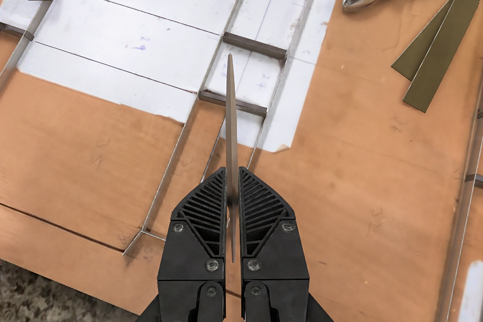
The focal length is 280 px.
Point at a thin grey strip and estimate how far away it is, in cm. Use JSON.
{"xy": [230, 97], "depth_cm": 18.1}
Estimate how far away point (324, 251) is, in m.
0.234
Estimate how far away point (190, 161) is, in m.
0.252
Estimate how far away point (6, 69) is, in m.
0.267
